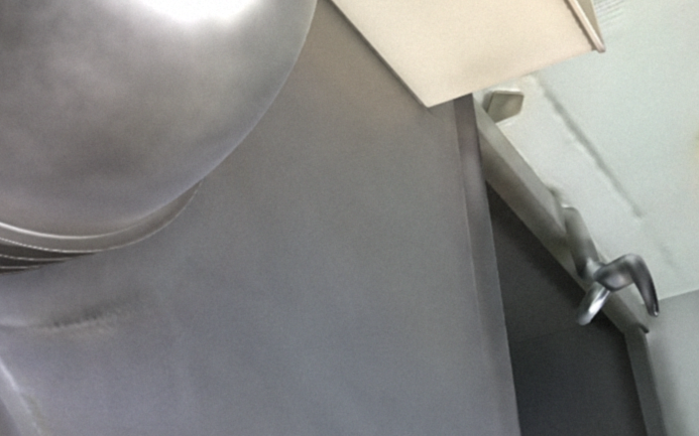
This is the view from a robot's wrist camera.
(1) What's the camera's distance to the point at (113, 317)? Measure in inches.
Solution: around 10.7 inches
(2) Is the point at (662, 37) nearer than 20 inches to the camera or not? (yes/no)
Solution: no
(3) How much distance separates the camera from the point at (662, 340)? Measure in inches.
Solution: around 43.7 inches
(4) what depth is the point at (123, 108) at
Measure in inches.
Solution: around 7.4 inches
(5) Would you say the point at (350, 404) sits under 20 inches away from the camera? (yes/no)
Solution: yes
